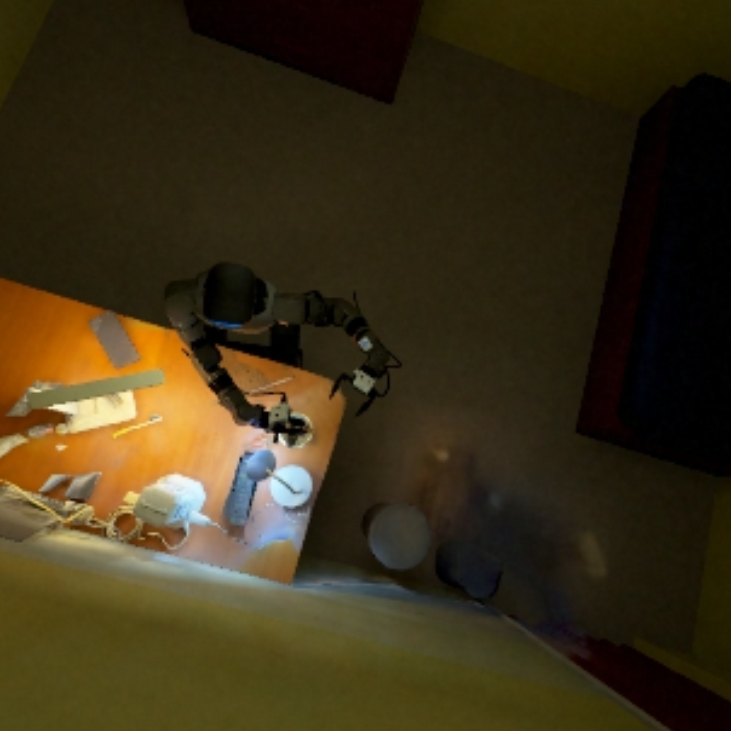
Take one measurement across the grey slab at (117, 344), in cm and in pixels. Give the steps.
True size ≈ 17.6 cm
Edge pixels: (99, 314), (129, 365)
Apparent size = sqrt((129 - 99)^2 + (365 - 314)^2) = 59 px
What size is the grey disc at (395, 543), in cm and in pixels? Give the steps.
True size ≈ 22.6 cm
Edge pixels: (395, 503), (395, 568)
Apparent size = 568 - 503 = 65 px
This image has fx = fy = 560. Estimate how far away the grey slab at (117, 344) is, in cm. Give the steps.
Depth = focal length * true size / apparent size = 560 * 17.6 / 59 = 167.1 cm
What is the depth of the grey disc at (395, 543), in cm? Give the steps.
Depth = focal length * true size / apparent size = 560 * 22.6 / 65 = 194.7 cm
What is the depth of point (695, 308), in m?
2.377
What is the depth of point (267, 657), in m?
0.982
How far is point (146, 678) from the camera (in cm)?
76.4
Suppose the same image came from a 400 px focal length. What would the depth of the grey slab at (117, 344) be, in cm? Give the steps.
Depth = focal length * true size / apparent size = 400 * 17.6 / 59 = 119.3 cm
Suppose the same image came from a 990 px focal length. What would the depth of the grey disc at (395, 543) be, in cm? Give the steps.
Depth = focal length * true size / apparent size = 990 * 22.6 / 65 = 344.2 cm
